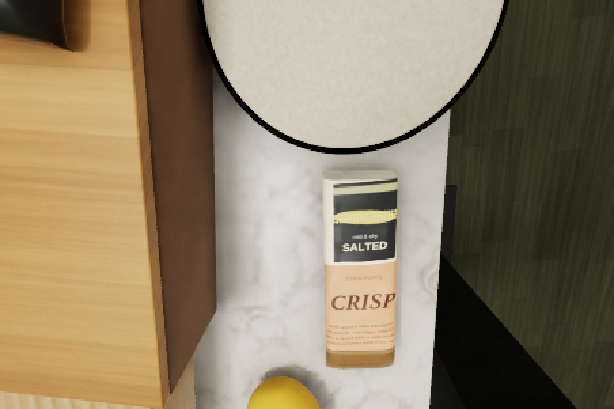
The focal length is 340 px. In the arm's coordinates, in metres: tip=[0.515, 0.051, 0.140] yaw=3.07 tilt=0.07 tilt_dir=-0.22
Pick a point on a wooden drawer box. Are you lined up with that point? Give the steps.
Wooden drawer box: at (174, 2)
Going straight down, the gripper lands at: (303, 216)
Error right in the image: about -0.072 m
Error up in the image: about 0.147 m
Image right, in the arm's axes = (cos(yaw), sin(yaw)) = (cos(3.07), sin(3.07)) = (-0.997, 0.072)
Image up, in the arm's axes = (-sin(yaw), cos(yaw)) = (-0.072, -0.997)
Move = error right * image right + error up * image up = -0.072 * (-0.997, 0.072) + 0.147 * (-0.072, -0.997) = (0.061, -0.152) m
Goal = tip + move = (0.515, 0.051) + (0.061, -0.152) = (0.576, -0.101) m
Distance to move = sqrt(0.061^2 + (-0.152)^2) = 0.164 m
Lined up (within 0.02 m)? 0.164 >= 0.02, so no
